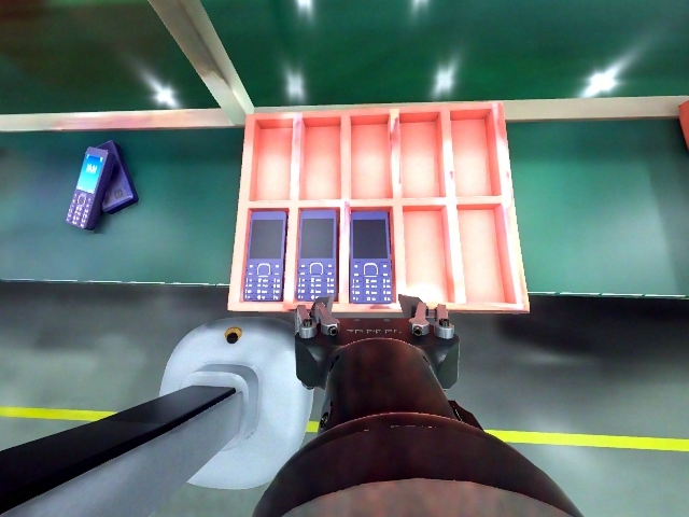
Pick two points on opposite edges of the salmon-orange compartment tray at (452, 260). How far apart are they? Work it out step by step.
Actual size ≈ 39.3 cm
Edge pixels: (238, 207), (514, 207)
Apparent size = 514 - 238 = 276 px
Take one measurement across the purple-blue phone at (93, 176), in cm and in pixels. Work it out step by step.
Actual size ≈ 13.0 cm
Edge pixels: (79, 227), (102, 149)
Apparent size = sqrt((102 - 79)^2 + (227 - 149)^2) = 81 px
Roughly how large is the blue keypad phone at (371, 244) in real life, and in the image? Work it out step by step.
Actual size ≈ 13.3 cm
Edge pixels: (371, 211), (371, 304)
Apparent size = 304 - 211 = 93 px
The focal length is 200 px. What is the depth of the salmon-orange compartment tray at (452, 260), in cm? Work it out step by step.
Depth = focal length * actual size / apparent size = 200 * 39.3 / 276 = 28.5 cm
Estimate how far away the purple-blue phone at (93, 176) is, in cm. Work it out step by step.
Depth = focal length * actual size / apparent size = 200 * 13.0 / 81 = 32.1 cm
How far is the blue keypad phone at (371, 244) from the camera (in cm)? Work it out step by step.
Depth = focal length * actual size / apparent size = 200 * 13.3 / 93 = 28.6 cm
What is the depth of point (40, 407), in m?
1.011
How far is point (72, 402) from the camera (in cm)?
100.8
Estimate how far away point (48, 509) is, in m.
0.237
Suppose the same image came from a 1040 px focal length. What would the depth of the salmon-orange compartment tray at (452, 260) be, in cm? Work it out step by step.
Depth = focal length * actual size / apparent size = 1040 * 39.3 / 276 = 148.1 cm
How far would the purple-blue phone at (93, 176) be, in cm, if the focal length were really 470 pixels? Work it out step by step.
Depth = focal length * actual size / apparent size = 470 * 13.0 / 81 = 75.4 cm
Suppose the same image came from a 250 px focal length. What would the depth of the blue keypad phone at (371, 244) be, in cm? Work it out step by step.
Depth = focal length * actual size / apparent size = 250 * 13.3 / 93 = 35.8 cm
